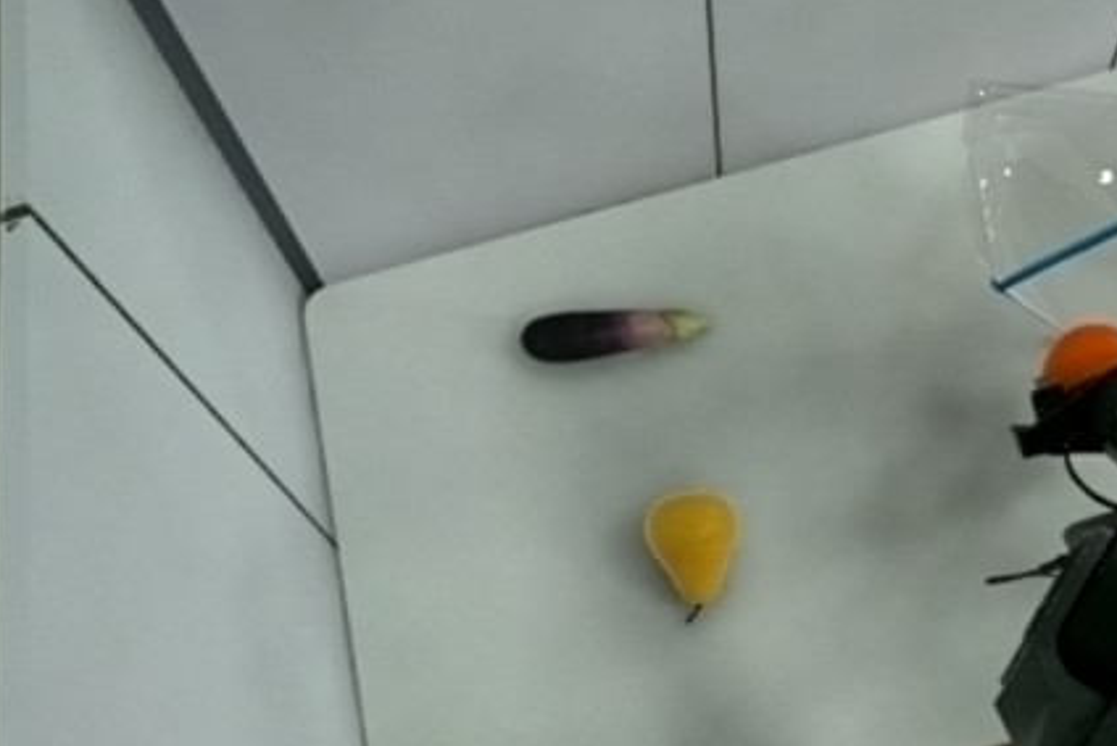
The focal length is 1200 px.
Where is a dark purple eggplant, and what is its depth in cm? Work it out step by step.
Location: (609, 333)
Edges: (519, 340), (700, 328)
Apparent size = sqrt((700 - 519)^2 + (340 - 328)^2) = 181 px
Physical size: about 16.1 cm
Depth = focal length * physical size / apparent size = 1200 * 16.1 / 181 = 106.7 cm
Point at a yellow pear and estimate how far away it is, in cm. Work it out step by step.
Location: (696, 573)
Edges: (676, 495), (718, 585)
Apparent size = sqrt((718 - 676)^2 + (585 - 495)^2) = 99 px
Physical size: about 7.9 cm
Depth = focal length * physical size / apparent size = 1200 * 7.9 / 99 = 95.8 cm
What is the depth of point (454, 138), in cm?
104.9
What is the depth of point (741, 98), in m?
1.105
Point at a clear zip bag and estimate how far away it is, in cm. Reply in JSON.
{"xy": [1052, 214], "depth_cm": 92.6}
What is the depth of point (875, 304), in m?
1.084
